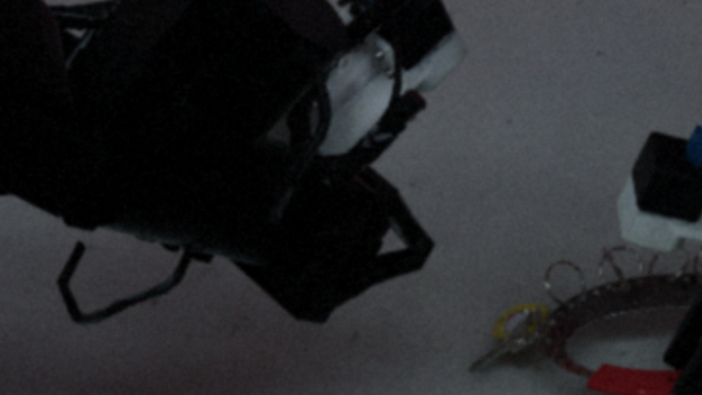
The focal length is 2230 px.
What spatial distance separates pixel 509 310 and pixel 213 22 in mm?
401

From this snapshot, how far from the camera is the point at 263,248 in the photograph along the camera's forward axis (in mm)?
955

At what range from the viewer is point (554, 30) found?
1.421 m

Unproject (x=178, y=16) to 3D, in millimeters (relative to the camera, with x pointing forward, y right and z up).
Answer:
(858, -66, 69)

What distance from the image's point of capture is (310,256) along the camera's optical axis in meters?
0.963

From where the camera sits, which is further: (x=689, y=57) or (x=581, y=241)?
(x=689, y=57)

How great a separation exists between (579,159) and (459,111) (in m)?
0.088

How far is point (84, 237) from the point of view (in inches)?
51.82

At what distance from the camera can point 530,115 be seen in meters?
1.360

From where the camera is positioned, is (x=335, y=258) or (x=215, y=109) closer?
(x=215, y=109)

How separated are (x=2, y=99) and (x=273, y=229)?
15.2 centimetres

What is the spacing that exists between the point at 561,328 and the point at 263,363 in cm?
16.9

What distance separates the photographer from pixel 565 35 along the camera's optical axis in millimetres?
1416

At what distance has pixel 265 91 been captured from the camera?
2.869 ft

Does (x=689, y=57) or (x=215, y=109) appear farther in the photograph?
(x=689, y=57)

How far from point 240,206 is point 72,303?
3.18 inches

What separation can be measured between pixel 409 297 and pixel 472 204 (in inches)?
3.31

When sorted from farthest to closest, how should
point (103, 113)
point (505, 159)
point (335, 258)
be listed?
point (505, 159) → point (335, 258) → point (103, 113)

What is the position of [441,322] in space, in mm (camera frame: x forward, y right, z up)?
(1232, 50, -69)

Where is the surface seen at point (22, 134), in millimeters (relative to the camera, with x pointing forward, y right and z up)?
(849, -125, 24)

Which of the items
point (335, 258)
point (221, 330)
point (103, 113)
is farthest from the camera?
point (221, 330)

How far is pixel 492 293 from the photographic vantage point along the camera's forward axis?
1245 mm

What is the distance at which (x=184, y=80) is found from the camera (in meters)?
0.876
